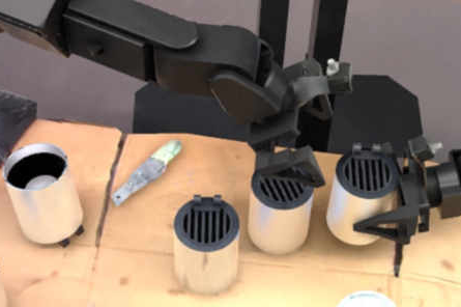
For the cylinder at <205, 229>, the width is 0.3 feet.
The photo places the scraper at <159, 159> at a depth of 5.2 feet.
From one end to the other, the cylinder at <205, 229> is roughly 0.4 feet.
